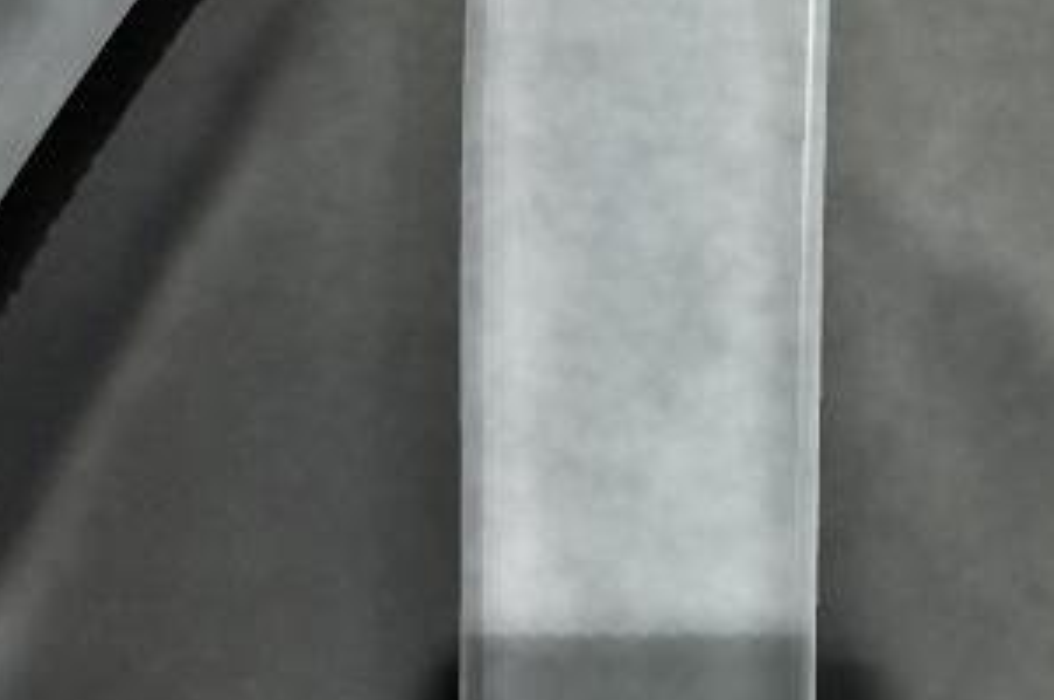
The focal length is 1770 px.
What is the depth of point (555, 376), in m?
0.11
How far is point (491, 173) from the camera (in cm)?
11.5
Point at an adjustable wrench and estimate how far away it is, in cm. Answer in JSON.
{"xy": [579, 278], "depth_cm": 11.3}
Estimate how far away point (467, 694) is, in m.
0.10
